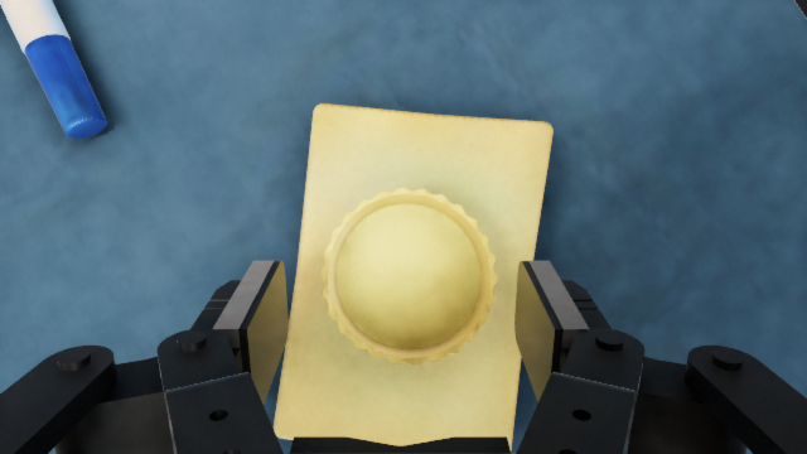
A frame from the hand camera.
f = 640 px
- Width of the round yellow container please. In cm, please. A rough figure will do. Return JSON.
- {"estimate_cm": 5}
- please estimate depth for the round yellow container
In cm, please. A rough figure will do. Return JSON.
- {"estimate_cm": 18}
